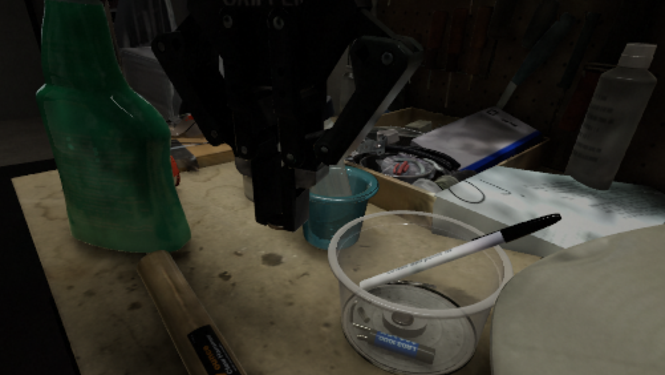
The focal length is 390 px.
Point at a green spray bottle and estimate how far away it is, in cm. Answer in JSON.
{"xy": [121, 132], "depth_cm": 30.6}
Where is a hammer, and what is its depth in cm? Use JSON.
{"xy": [211, 359], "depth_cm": 23.3}
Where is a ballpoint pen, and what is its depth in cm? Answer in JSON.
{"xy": [495, 237], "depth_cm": 26.1}
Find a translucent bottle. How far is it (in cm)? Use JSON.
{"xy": [633, 95], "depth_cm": 40.2}
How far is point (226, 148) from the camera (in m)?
0.564
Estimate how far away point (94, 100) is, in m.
0.298
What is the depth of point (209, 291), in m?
0.318
